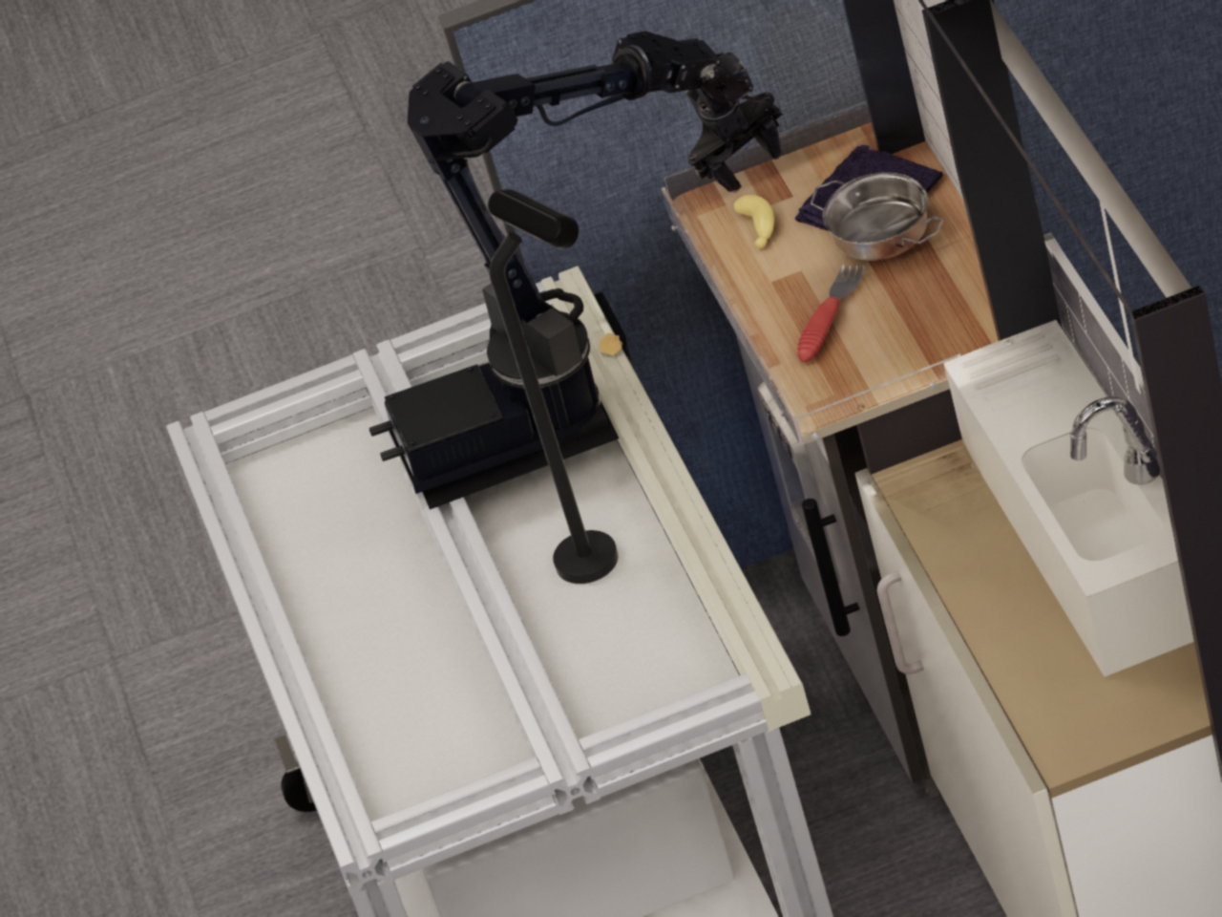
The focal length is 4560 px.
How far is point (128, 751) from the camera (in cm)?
489.9
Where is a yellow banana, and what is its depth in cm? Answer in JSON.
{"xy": [762, 218], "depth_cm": 444.3}
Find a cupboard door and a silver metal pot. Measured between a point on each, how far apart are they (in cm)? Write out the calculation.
Cupboard door: pixel (1017, 827), depth ≈ 410.6 cm
Silver metal pot: pixel (889, 202), depth ≈ 443.2 cm
Offset in the image plane ≈ 58.8 cm
Depth offset = 443.2 − 410.6 = 32.6 cm
Straight-line distance = √(offset in the image plane² + depth offset²) = √(58.8² + 32.6²) = 67.2 cm
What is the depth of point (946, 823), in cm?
455.5
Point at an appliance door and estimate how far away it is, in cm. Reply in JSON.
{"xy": [817, 529], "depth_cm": 436.9}
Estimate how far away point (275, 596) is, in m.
4.224
